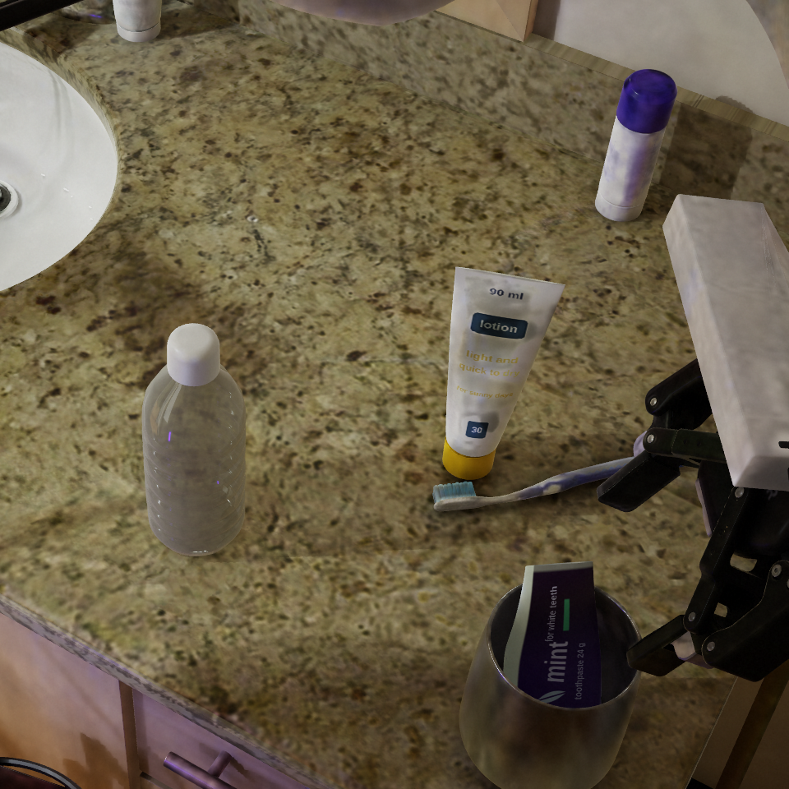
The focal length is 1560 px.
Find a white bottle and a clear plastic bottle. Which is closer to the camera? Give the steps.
White bottle: pixel (620, 185), depth ~ 111.0 cm
Clear plastic bottle: pixel (213, 471), depth ~ 87.0 cm
Comparison: 87.0 < 111.0
Answer: clear plastic bottle
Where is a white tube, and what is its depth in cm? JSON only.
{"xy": [499, 357], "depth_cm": 90.2}
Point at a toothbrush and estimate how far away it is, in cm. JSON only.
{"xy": [441, 494], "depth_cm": 95.6}
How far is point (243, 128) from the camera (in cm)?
119.7
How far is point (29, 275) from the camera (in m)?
1.287
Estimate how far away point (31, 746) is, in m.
1.089
